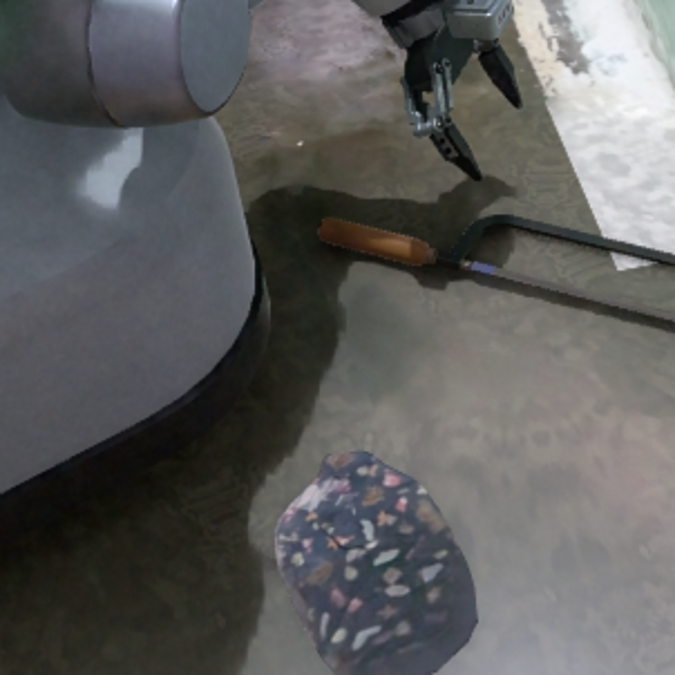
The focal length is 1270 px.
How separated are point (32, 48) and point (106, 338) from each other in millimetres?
242

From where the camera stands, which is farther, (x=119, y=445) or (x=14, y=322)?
(x=119, y=445)

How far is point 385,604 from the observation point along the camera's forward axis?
893mm

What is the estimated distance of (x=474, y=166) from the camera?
1051 mm

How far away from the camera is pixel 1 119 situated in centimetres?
88.3

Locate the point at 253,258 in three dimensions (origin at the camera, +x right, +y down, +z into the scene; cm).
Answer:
(-6.6, -6.3, 101.5)

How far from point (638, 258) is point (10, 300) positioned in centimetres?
55.5

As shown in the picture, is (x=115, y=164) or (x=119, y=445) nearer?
(x=115, y=164)

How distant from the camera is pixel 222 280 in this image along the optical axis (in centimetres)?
91.0

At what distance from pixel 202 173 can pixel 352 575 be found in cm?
30.2

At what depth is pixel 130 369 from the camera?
0.872m

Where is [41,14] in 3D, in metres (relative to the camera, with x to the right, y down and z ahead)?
(-0.148, -0.162, 0.642)

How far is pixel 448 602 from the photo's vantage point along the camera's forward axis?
0.892m

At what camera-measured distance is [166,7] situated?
25.04 inches

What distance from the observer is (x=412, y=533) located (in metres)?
0.934

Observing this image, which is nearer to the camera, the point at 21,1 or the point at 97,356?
the point at 21,1

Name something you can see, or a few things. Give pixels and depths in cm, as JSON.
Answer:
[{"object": "hacksaw", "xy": [336, 226], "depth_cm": 114.0}]

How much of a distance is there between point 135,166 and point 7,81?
0.616 ft
